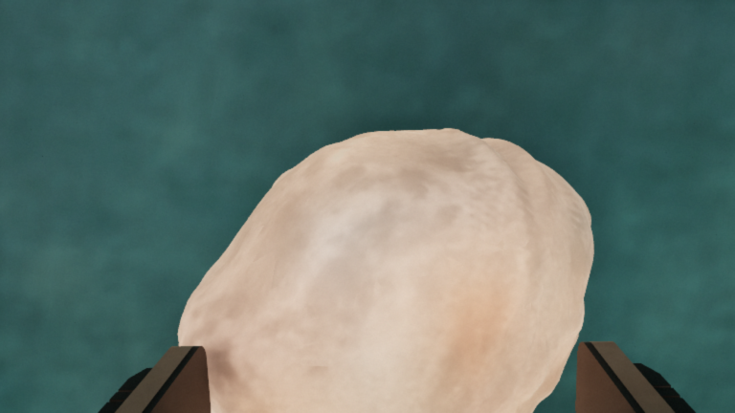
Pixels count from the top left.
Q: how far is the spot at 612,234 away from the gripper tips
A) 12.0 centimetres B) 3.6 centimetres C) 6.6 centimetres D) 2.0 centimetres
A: A) 12.0 centimetres
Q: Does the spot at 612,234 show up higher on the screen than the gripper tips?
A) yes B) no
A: A) yes
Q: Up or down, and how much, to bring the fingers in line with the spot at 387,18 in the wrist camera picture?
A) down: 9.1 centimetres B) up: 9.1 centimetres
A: B) up: 9.1 centimetres
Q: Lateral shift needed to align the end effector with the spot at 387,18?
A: left: 0.2 centimetres
